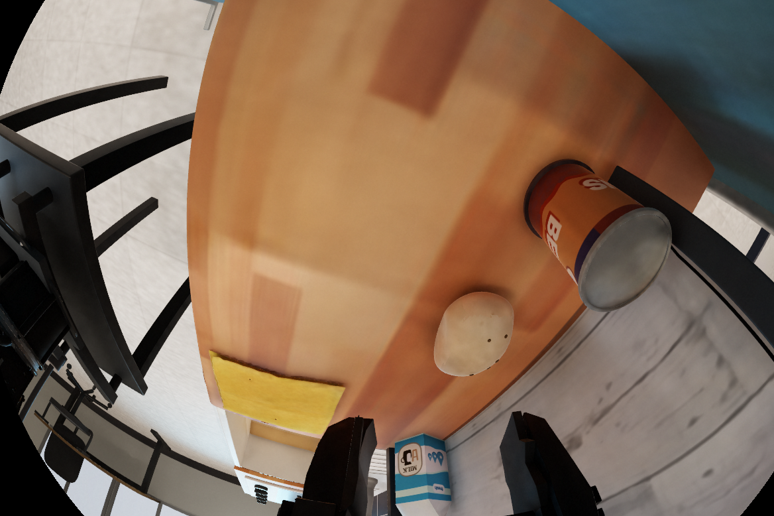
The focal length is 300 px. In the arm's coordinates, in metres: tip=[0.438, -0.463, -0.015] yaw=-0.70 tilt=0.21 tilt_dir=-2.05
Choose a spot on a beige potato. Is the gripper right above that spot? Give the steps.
Beige potato: pixel (484, 319)
Spot straight below the gripper: (422, 295)
Gap right in the picture ≈ 0.028 m
Gap up in the picture ≈ 0.008 m (measured in the arm's xy plane; from this camera angle, the point appears below the landing spot)
Picture right, in the arm's axes = (cos(yaw), sin(yaw)) = (cos(-0.70), sin(-0.70)) = (0.765, -0.644)
Picture up, in the arm's axes = (-sin(yaw), cos(yaw)) = (0.644, 0.765)
Move = gap right × picture right + gap up × picture up = 0.028 × (0.765, -0.644) + 0.008 × (0.644, 0.765) = (0.027, -0.012) m
New position = tip + move = (0.438, -0.463) + (0.027, -0.012) = (0.465, -0.475) m
Distance to move = √(0.027² + (-0.012)²) = 0.030 m
Lined up (within 0.02 m)? 0.030 ≥ 0.02, so no
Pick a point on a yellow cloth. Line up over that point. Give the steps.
Yellow cloth: pixel (248, 384)
Spot straight below the gripper: (422, 295)
Gap right in the picture ≈ -0.139 m
Gap up in the picture ≈ -0.095 m
Picture right, in the arm's axes = (cos(yaw), sin(yaw)) = (cos(-0.70), sin(-0.70)) = (0.765, -0.644)
Picture up, in the arm's axes = (-sin(yaw), cos(yaw)) = (0.644, 0.765)
Move = gap right × picture right + gap up × picture up = -0.139 × (0.765, -0.644) + (-0.095) × (0.644, 0.765) = (-0.168, 0.017) m
New position = tip + move = (0.438, -0.463) + (-0.168, 0.017) = (0.270, -0.446) m
Distance to move = √((-0.168)² + 0.017²) = 0.169 m
Lined up before the move (within 0.02 m)? 0.169 ≥ 0.02, so no
